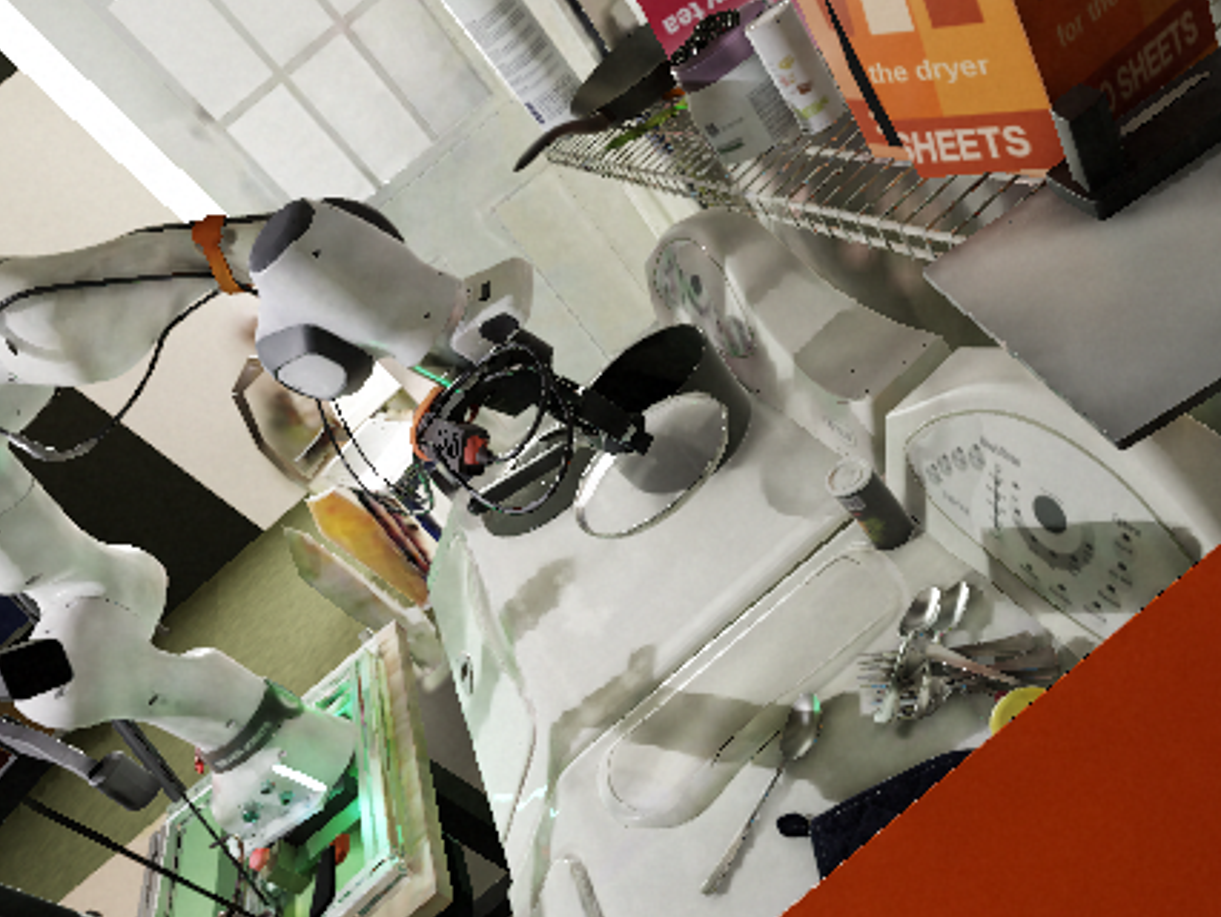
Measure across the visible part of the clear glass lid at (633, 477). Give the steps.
Physical size ~ 19.1 cm
Edges: (576, 524), (725, 405)
Apparent size = sqrt((725 - 576)**2 + (524 - 405)**2) = 191 px
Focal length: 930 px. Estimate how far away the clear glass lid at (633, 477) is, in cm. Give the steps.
Depth = focal length * physical size / apparent size = 930 * 19.1 / 191 = 93.0 cm
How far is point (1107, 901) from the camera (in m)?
0.279
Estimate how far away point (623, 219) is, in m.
2.457
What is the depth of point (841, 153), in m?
0.704
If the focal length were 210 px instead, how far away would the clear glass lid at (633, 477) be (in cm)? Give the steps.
Depth = focal length * physical size / apparent size = 210 * 19.1 / 191 = 21.0 cm
